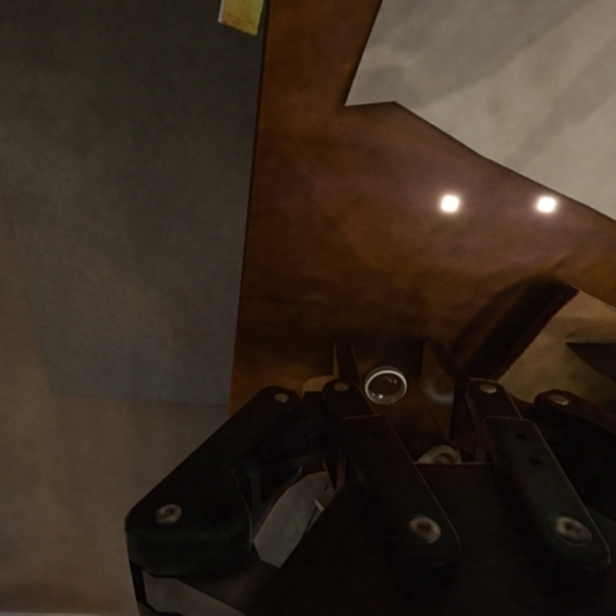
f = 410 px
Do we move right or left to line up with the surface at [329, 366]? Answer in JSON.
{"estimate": "left"}
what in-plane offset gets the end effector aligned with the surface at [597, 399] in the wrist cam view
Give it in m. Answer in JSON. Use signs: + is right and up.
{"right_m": 0.097, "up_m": -0.022}
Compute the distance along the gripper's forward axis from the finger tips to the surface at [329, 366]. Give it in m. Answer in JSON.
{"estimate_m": 0.005}
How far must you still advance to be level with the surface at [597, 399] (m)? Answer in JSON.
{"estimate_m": 0.006}
